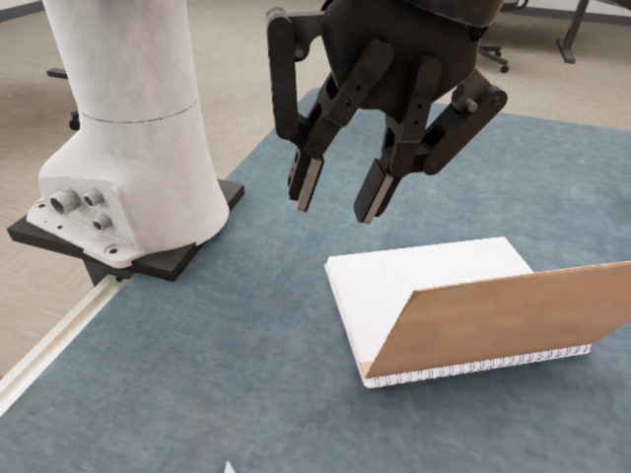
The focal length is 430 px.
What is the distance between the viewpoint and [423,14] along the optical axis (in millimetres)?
199

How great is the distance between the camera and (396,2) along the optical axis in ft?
0.637

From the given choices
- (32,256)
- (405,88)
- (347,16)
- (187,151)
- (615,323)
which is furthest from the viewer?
(32,256)

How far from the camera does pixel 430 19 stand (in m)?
0.201

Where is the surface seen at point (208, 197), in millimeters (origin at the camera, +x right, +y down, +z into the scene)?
(-115, -42, 460)

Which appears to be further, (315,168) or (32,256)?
(32,256)

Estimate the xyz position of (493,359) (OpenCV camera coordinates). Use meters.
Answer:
(0.148, 0.102, 0.357)

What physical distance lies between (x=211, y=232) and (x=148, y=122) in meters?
0.138

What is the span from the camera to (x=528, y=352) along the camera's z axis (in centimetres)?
36.1

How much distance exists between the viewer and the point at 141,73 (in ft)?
1.149

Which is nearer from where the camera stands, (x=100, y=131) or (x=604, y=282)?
(x=604, y=282)

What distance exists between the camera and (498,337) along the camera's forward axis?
0.312 meters

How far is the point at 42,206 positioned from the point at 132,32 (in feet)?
0.900

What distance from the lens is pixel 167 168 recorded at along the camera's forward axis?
16.08 inches

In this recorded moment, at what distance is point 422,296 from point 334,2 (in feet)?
0.495

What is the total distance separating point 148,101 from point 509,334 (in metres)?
0.344

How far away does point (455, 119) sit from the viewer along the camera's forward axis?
9.58 inches

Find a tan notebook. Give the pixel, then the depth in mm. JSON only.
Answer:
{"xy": [557, 313], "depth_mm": 292}
